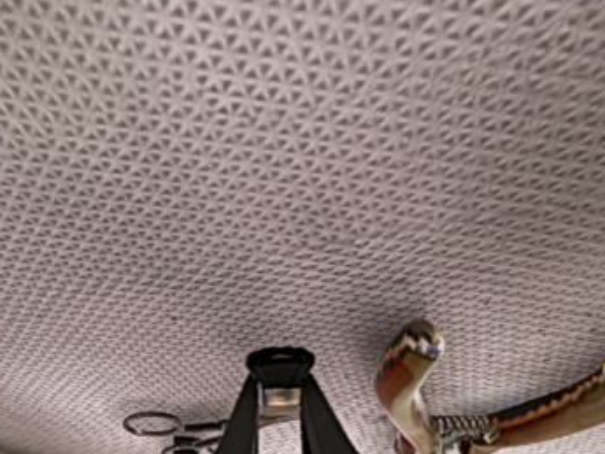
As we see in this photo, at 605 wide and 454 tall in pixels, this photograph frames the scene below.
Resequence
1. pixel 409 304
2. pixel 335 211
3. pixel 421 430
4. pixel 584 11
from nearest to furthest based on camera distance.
pixel 584 11 → pixel 335 211 → pixel 409 304 → pixel 421 430

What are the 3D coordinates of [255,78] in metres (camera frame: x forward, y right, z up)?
(0.071, -0.009, 0.024)

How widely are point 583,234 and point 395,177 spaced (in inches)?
1.85

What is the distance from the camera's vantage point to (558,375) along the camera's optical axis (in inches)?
5.31

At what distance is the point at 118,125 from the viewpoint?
0.243 feet

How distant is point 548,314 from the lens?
0.114 meters

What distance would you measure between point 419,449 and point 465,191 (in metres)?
0.106

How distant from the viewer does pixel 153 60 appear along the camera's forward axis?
0.223 ft

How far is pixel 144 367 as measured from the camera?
0.126 m

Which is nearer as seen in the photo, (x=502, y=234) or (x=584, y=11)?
(x=584, y=11)

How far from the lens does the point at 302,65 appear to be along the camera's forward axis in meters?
0.070

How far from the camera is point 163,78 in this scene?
0.070 meters

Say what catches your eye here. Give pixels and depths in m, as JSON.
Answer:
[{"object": "small silver scissors", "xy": [213, 426], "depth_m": 0.147}, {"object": "small black brush", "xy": [290, 365], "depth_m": 0.099}, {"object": "needle-nose pliers", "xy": [414, 340], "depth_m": 0.104}]

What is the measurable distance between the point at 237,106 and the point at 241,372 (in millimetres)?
92

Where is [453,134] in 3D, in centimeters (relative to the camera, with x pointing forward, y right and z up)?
(7.9, 2.7, 1.6)

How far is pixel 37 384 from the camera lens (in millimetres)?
133

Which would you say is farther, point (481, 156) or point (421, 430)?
point (421, 430)

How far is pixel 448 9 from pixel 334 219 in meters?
0.041
